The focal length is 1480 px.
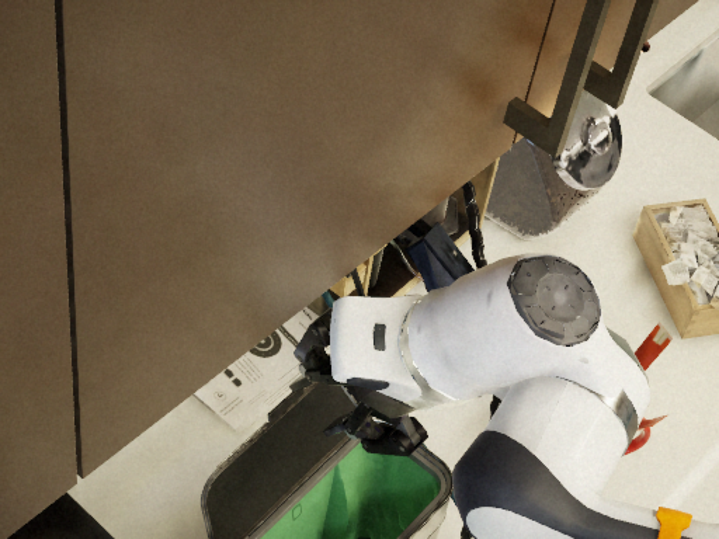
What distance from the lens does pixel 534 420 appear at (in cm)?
104.2

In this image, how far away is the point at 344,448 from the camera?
57.57 inches

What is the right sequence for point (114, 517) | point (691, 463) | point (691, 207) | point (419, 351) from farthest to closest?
point (691, 207) → point (691, 463) → point (114, 517) → point (419, 351)

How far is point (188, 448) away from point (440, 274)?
58.8 centimetres

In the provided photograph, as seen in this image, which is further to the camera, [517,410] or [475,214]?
[475,214]

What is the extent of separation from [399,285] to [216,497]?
0.603 m

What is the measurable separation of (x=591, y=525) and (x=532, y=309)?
0.152m

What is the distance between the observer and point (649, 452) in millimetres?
1758

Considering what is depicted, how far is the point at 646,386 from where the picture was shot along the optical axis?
109.4 cm

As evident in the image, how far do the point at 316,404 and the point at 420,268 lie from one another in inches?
9.63

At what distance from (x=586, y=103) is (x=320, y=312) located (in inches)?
16.80

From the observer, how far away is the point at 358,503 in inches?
60.32

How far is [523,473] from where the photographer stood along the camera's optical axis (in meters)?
1.011

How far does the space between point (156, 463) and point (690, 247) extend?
0.727 m

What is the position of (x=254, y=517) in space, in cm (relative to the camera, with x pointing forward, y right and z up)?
(137.9, -9.8, -23.1)

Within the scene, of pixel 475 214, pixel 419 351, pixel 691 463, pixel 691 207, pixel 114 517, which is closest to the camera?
pixel 419 351

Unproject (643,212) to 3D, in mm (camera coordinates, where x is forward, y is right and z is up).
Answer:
(1936, 372, 74)

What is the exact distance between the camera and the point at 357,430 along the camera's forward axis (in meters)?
1.268

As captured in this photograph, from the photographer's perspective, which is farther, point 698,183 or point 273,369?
point 698,183

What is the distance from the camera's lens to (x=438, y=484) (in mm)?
1457

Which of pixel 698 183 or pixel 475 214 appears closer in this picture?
pixel 475 214

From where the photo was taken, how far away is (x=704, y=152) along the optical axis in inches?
82.70

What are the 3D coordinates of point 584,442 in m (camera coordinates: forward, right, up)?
(1.037, 0.158, -0.122)
